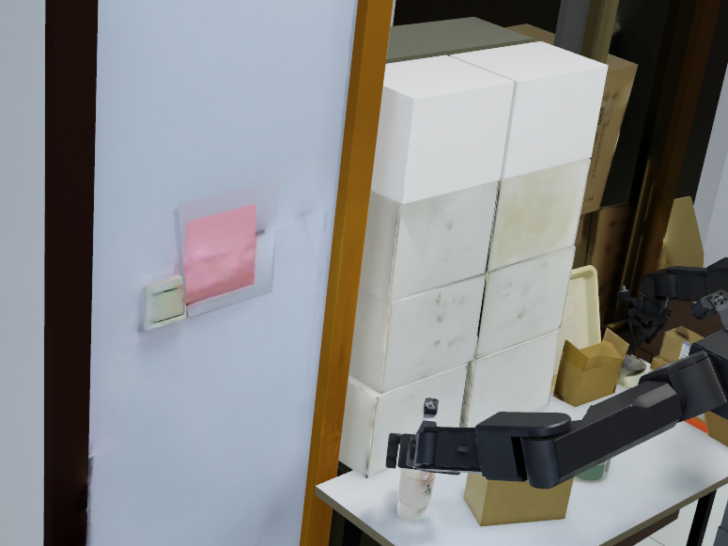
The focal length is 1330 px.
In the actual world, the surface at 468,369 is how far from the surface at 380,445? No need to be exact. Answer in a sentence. The surface at 468,369 and the surface at 380,445 sit about 0.3 m from each other.
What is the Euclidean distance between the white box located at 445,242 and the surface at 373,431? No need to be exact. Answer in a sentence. Going straight from the white box located at 445,242 to the surface at 373,431 covers 0.4 m.
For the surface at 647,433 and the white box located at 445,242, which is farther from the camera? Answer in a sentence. Of the surface at 647,433 and the white box located at 445,242, the one farther from the camera is the white box located at 445,242.
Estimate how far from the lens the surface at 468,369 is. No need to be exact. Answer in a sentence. The picture puts the surface at 468,369 at a depth of 3.0 m.
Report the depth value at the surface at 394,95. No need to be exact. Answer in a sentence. The distance from the camera to the surface at 394,95 is 2.5 m.
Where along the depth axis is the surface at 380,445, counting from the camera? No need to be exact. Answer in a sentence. In this image, the depth of the surface at 380,445 is roughly 2.8 m.
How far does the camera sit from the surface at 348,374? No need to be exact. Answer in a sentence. The z-distance from the camera to the surface at 348,374 is 2.8 m.
